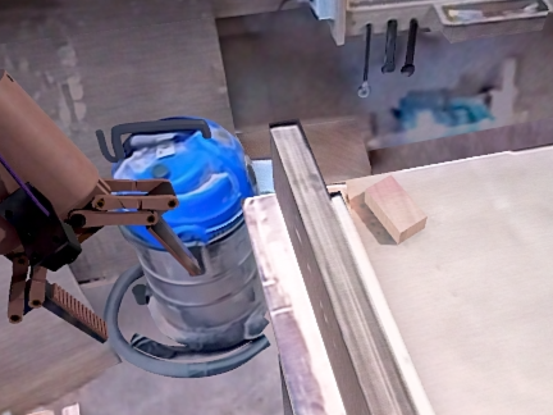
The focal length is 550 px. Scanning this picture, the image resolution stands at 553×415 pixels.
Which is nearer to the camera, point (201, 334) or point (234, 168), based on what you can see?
point (234, 168)

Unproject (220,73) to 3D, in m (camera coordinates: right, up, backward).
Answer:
(-0.154, 0.374, -1.639)

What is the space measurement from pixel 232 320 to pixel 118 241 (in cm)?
46.5

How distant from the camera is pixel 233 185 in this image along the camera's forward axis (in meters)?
1.294

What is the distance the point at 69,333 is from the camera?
4.973 feet

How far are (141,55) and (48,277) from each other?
64.1 centimetres

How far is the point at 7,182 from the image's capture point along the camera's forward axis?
0.349 meters

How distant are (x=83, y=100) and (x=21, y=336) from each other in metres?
0.654

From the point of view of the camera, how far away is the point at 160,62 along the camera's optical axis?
5.245 ft

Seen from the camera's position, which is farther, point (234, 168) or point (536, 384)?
point (234, 168)

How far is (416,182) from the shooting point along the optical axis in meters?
0.774

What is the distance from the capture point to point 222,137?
1.331 m

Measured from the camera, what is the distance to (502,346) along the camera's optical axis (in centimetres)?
58.1

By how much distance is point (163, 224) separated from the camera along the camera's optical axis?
408 mm

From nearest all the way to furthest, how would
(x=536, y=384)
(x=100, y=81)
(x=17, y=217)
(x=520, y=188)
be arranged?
1. (x=17, y=217)
2. (x=536, y=384)
3. (x=520, y=188)
4. (x=100, y=81)

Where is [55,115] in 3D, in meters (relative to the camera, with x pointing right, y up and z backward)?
(-0.601, 0.245, -1.601)

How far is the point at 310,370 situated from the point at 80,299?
108.4 centimetres

